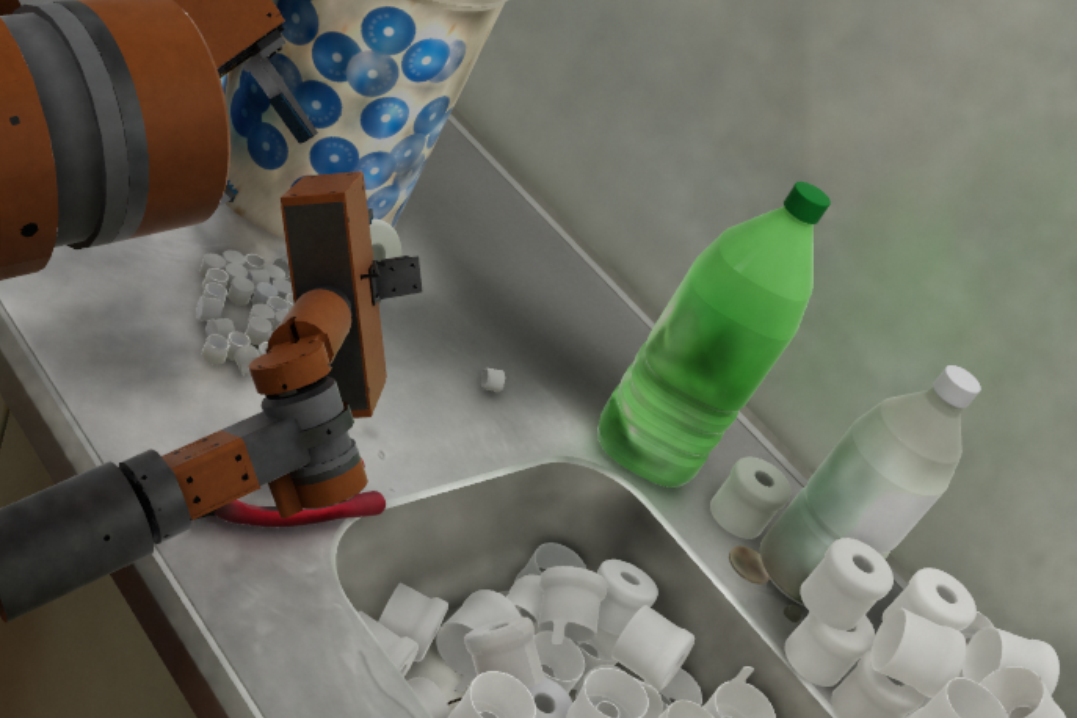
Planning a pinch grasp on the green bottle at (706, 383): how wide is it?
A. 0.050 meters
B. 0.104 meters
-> B.
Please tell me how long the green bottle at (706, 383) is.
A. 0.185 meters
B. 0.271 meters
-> B.
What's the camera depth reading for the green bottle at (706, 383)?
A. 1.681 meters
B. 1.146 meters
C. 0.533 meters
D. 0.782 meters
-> B.
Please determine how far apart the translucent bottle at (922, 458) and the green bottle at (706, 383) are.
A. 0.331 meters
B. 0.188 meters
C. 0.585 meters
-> B.
